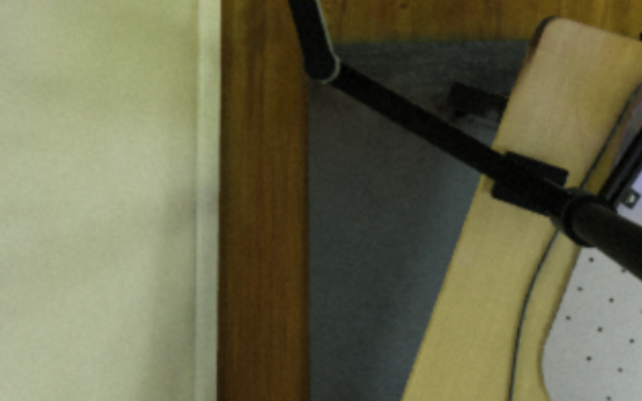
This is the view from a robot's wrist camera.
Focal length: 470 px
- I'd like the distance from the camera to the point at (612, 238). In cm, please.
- 30 cm
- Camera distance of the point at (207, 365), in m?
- 1.60 m
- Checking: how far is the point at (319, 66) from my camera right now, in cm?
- 36 cm
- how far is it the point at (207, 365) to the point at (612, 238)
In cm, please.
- 148 cm
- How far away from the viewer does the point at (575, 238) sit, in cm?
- 37 cm
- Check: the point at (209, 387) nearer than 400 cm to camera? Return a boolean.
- True
